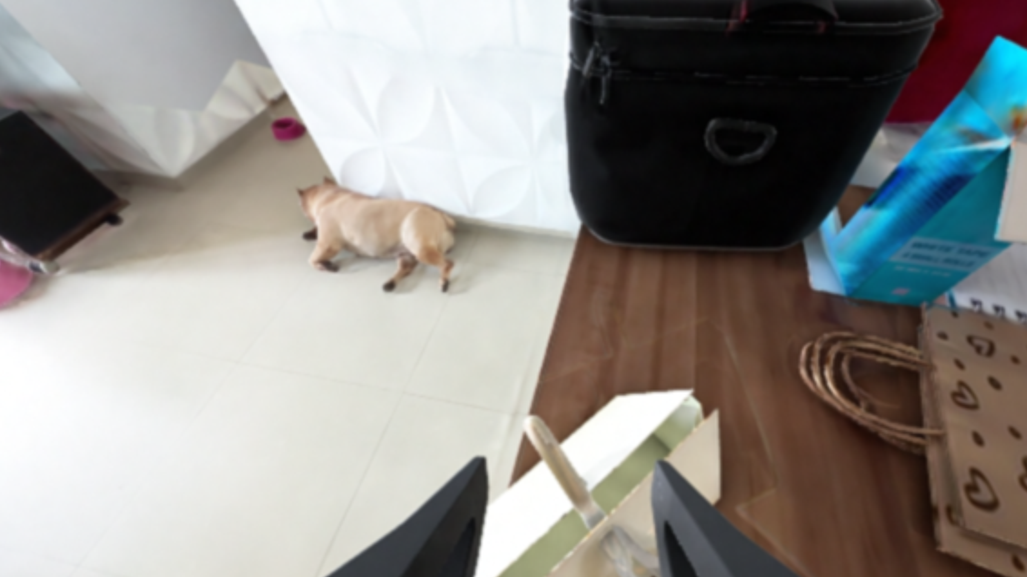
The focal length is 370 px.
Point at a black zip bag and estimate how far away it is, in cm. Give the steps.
Pixel: (692, 49)
Edge pixels: (564, 72), (904, 83)
Apparent size = √((904 − 564)² + (83 − 72)²) = 340 px
Physical size ≈ 18.9 cm
Depth = focal length × physical size ÷ apparent size = 370 × 18.9 ÷ 340 = 20.6 cm
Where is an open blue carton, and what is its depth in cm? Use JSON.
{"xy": [982, 184], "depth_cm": 19.5}
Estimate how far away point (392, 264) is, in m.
1.51
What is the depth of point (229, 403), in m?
1.17
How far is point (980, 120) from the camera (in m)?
0.20
